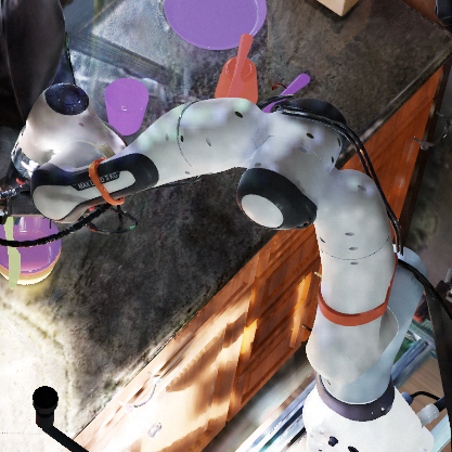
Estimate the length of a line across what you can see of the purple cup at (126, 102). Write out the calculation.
Actual span ≈ 10.1 cm
Opposite edges: (126, 78), (126, 135)
Span in pixels = 135 - 78 = 57 px
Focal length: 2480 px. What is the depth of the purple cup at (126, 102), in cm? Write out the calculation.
Depth = focal length · actual span / span in pixels = 2480 · 10.1 / 57 = 439.4 cm
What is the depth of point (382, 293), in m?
3.750
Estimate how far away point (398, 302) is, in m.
3.828
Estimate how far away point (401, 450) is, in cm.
404.3
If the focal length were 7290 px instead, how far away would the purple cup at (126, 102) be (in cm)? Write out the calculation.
Depth = focal length · actual span / span in pixels = 7290 · 10.1 / 57 = 1291.7 cm
